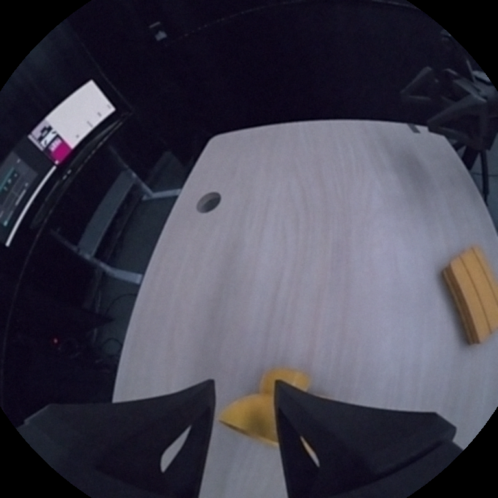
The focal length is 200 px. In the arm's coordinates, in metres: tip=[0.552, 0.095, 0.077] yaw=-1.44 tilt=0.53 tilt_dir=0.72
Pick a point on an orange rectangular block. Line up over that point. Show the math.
Orange rectangular block: pixel (464, 272)
Spot straight below the gripper: (272, 377)
Gap right in the picture ≈ 0.229 m
Gap up in the picture ≈ 0.064 m
Picture right, in the arm's axes = (cos(yaw), sin(yaw)) = (cos(-1.44), sin(-1.44)) = (0.130, -0.991)
Picture up, in the arm's axes = (-sin(yaw), cos(yaw)) = (0.991, 0.130)
Move = gap right · picture right + gap up · picture up = 0.229 · (0.130, -0.991) + 0.064 · (0.991, 0.130) = (0.093, -0.219) m
Target = tip + move = (0.552, 0.095) + (0.093, -0.219) = (0.645, -0.124) m
Length of the move = √(0.093² + (-0.219)²) = 0.238 m
Lined up to begin with (within 0.02 m)? 0.238 ≥ 0.02, so no
